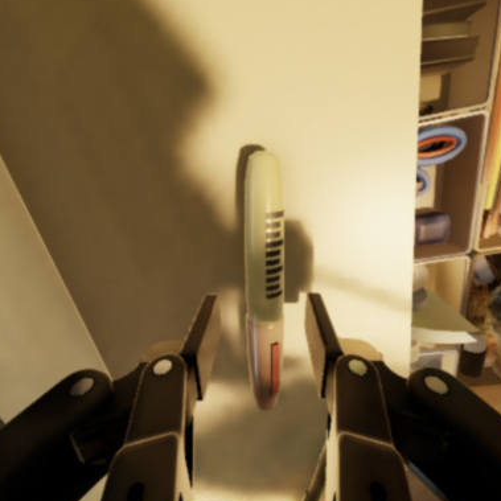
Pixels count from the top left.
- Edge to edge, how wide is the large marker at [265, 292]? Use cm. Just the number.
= 1.7
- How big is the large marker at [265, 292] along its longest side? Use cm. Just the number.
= 7.8
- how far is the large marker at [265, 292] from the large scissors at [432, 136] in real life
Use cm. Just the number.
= 26.7
